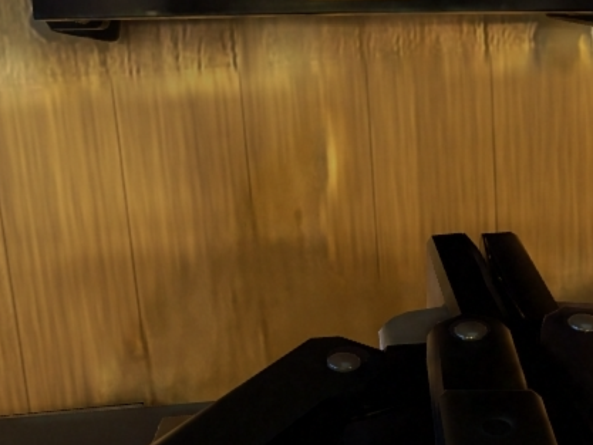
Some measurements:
Pixel (263,255) closer than 2000 millimetres to the lens? Answer: yep
Report the depth value at pixel (495,142). In mm, please. Use a full sentence. Answer: In this image, the depth of pixel (495,142) is roughly 1005 millimetres.
Let me know the depth of pixel (54,105). In mm, please. Use a full sentence. Answer: Pixel (54,105) has a depth from the camera of 1002 millimetres.
Please compute the straight-line distance between pixel (495,142) and pixel (441,179). In mm, please. Use a full sentence. Answer: Going straight from pixel (495,142) to pixel (441,179) covers 73 millimetres.
